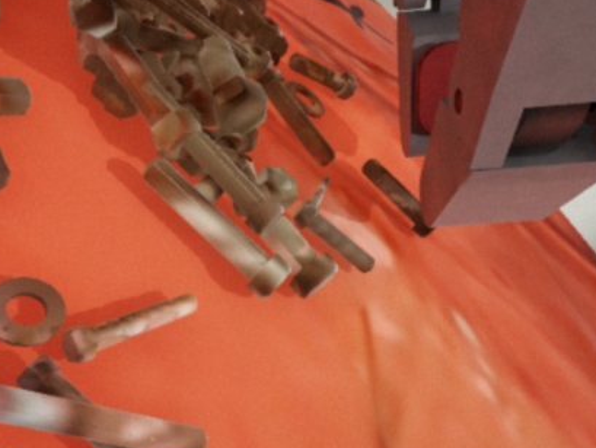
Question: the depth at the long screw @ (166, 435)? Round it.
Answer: 7 cm.

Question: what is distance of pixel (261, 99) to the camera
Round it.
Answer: 13 cm.

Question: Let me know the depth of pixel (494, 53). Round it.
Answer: 9 cm.

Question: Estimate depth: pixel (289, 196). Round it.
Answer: 13 cm.

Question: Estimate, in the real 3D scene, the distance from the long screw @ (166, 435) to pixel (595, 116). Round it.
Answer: 11 cm.

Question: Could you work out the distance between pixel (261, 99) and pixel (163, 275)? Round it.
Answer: 5 cm.

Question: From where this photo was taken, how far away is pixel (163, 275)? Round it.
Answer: 10 cm.

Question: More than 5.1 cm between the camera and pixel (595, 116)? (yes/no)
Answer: Yes.

